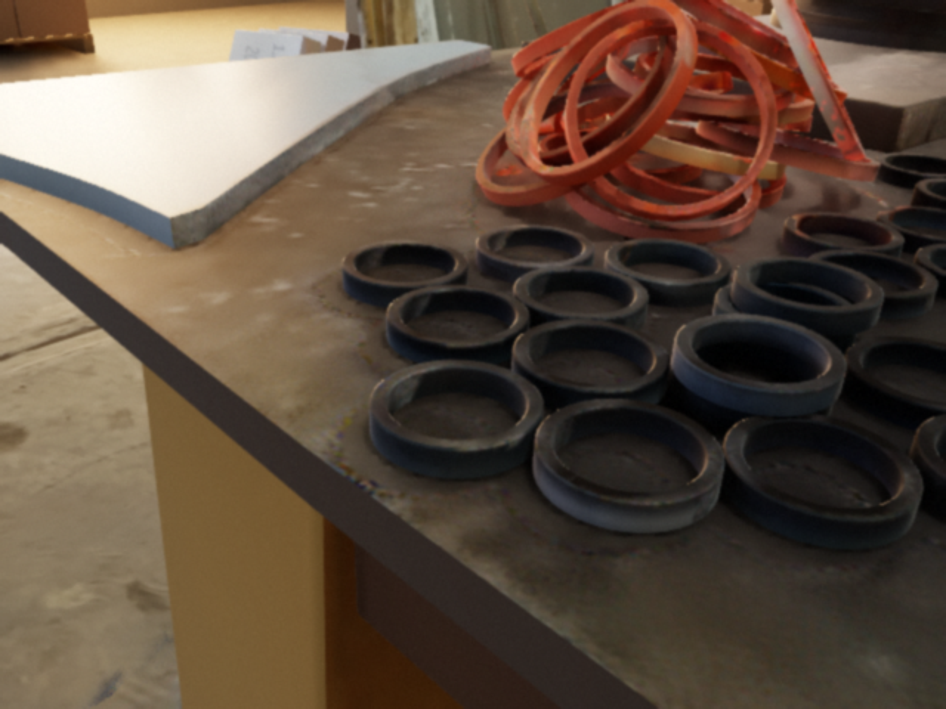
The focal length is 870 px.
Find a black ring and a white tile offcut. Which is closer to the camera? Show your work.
Black ring: at (464, 350), depth ≈ 14.2 cm
White tile offcut: at (249, 132), depth ≈ 25.1 cm
Depths: 14.2 < 25.1
Closer to the camera: black ring
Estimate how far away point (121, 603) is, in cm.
119.3
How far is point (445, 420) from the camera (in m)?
0.130
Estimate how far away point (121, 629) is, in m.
1.150
